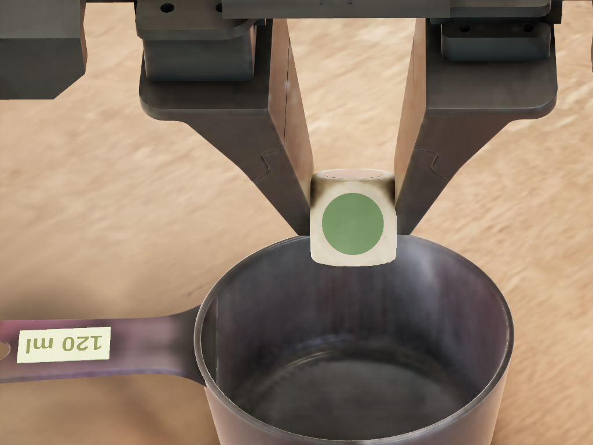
| the point at x=106, y=297 depth beyond the colour die near x=344, y=209 | 121 mm. |
| camera range to the point at x=281, y=338 | 653 mm. |
| depth at the point at x=121, y=380 | 657 mm. |
| the point at x=103, y=343 camera depth | 612 mm. |
| Euclidean distance the point at x=199, y=330 to the colour die near x=344, y=209 | 69 mm. |
| the point at x=199, y=330 depth value | 613 mm. |
| range to the point at x=473, y=441 | 603 mm. |
| the point at x=472, y=347 depth estimate | 639 mm. |
